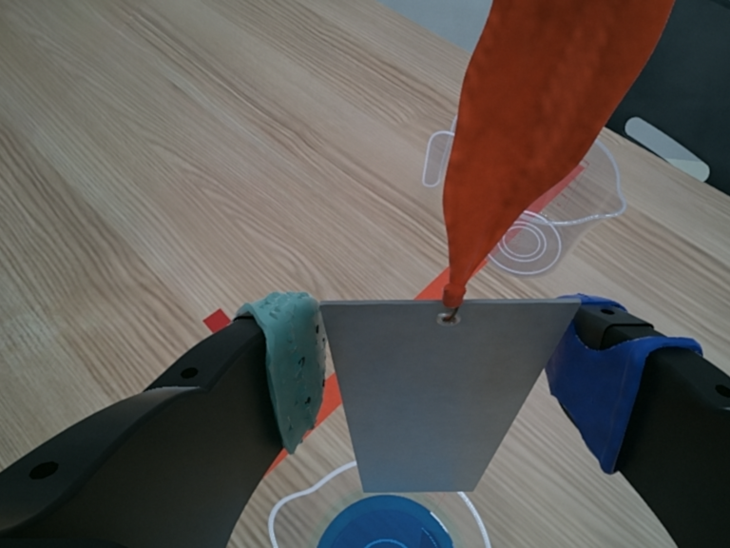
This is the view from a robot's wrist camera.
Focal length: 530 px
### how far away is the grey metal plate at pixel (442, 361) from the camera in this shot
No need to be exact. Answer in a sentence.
That's 11 cm.

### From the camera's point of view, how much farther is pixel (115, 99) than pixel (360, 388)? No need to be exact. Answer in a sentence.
I'd say 41 cm.

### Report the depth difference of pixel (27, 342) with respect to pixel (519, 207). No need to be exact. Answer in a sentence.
Pixel (27, 342) is farther by 32 cm.

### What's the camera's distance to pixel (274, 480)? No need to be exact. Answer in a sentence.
The depth is 33 cm.

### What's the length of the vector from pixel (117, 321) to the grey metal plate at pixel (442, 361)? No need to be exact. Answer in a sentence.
The distance is about 35 cm.

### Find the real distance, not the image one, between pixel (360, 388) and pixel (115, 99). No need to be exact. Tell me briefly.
approx 51 cm

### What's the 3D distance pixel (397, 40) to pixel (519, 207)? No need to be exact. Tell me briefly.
55 cm or so.

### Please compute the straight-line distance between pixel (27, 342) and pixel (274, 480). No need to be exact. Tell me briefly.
Somewhere around 21 cm.

